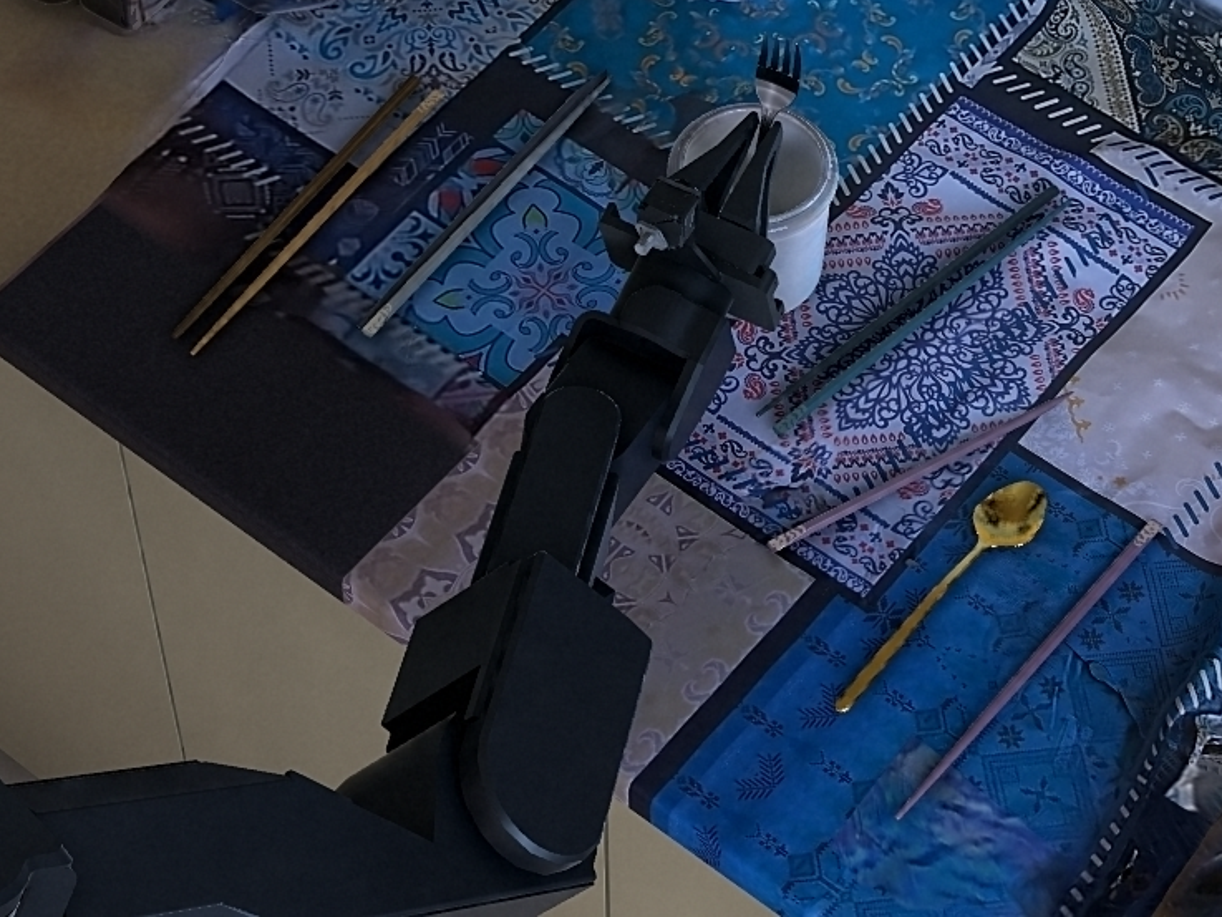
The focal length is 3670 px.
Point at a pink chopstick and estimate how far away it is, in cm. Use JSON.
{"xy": [796, 531], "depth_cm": 204.3}
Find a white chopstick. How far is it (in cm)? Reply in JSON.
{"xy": [438, 256], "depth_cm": 216.6}
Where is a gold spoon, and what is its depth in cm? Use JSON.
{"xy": [1010, 504], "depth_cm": 205.2}
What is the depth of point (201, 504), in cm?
221.1
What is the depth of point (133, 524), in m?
2.311
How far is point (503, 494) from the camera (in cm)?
187.2
